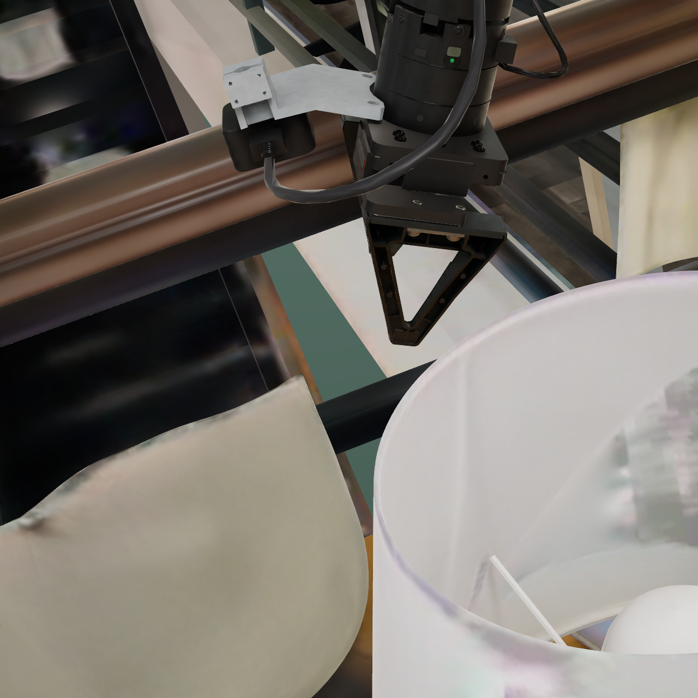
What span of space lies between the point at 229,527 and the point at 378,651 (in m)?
0.370

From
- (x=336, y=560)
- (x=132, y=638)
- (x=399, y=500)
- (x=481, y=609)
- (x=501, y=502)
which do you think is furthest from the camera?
(x=336, y=560)

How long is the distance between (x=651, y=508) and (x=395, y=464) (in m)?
0.134

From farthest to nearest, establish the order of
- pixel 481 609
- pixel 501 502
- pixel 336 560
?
1. pixel 336 560
2. pixel 481 609
3. pixel 501 502

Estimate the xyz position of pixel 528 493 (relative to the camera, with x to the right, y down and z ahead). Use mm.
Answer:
(58, 47, 432)

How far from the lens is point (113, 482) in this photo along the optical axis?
0.694 metres

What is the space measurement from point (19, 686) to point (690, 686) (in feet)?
1.587

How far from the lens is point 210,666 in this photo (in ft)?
2.247

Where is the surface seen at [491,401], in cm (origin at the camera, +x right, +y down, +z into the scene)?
(4.2, 1.6, 39.3)

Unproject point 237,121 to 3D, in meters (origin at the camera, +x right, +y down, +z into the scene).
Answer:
(-0.054, -0.111, 0.649)

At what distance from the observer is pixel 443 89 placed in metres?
0.621

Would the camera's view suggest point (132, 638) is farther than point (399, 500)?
Yes

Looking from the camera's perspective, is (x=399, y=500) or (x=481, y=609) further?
(x=481, y=609)

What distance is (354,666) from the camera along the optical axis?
789 millimetres

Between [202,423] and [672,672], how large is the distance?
469 mm

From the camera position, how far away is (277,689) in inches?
27.90

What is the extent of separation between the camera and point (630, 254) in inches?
41.97

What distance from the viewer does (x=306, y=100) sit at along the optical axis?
626 mm

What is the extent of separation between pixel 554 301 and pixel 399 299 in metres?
0.267

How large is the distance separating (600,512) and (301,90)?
0.281m

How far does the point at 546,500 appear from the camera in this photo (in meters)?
0.439

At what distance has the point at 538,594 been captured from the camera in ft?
1.553

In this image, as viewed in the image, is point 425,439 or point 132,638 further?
point 132,638
